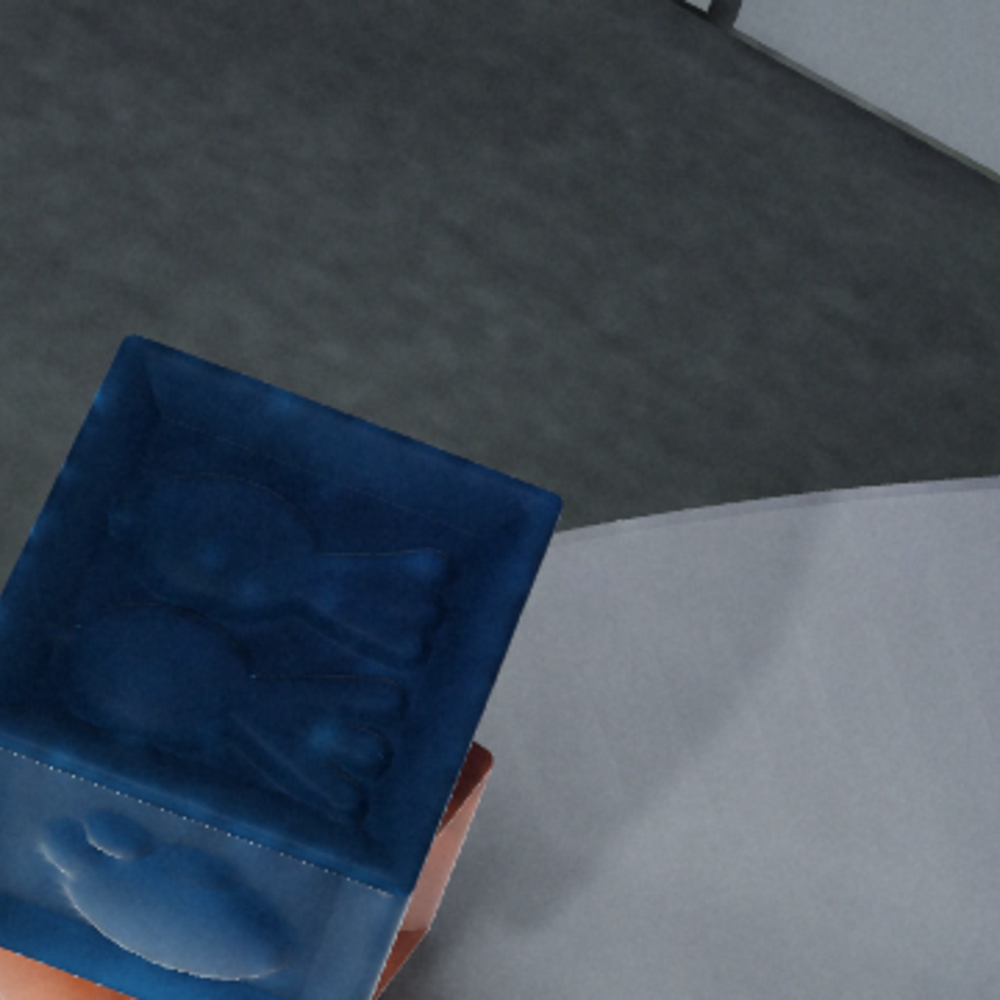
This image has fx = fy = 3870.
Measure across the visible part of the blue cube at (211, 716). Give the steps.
Actual span ≈ 7.5 cm
Opposite edges: (106, 988), (332, 408)
Span in pixels = √((332 - 106)² + (988 - 408)²) = 622 px
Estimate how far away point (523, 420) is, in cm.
144.4
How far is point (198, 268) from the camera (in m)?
1.448
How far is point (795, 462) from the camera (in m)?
1.459
